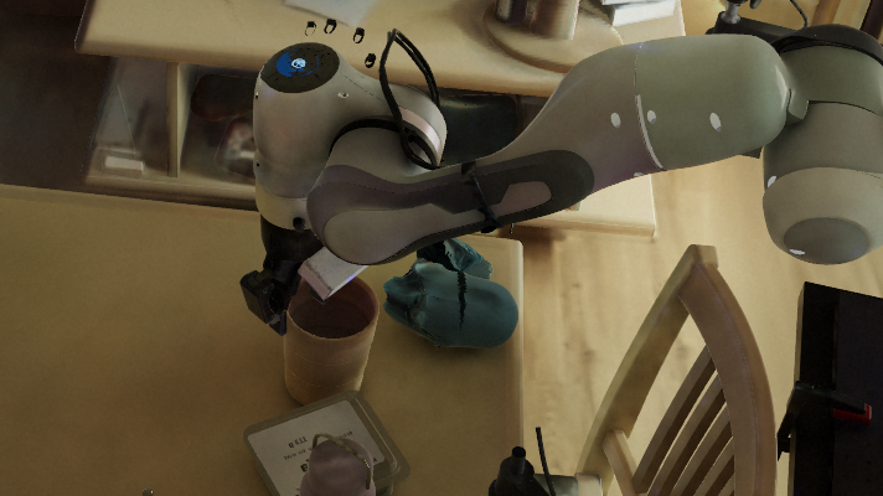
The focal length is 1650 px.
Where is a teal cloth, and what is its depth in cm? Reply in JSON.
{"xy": [485, 310], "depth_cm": 188.1}
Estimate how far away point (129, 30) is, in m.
2.810
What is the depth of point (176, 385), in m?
1.853
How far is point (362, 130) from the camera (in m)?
1.476
